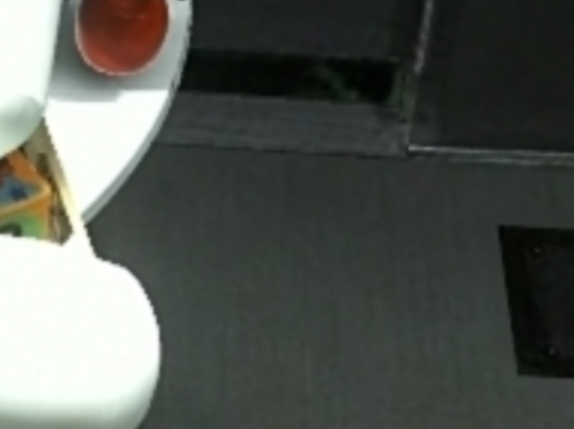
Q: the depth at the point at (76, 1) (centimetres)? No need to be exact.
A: I'd say 212 cm.
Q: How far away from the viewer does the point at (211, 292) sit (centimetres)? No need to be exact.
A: Approximately 292 cm.
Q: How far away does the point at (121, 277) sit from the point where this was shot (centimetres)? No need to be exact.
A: Roughly 126 cm from the viewpoint.
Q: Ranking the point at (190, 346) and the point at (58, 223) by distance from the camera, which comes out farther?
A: It's the point at (190, 346).
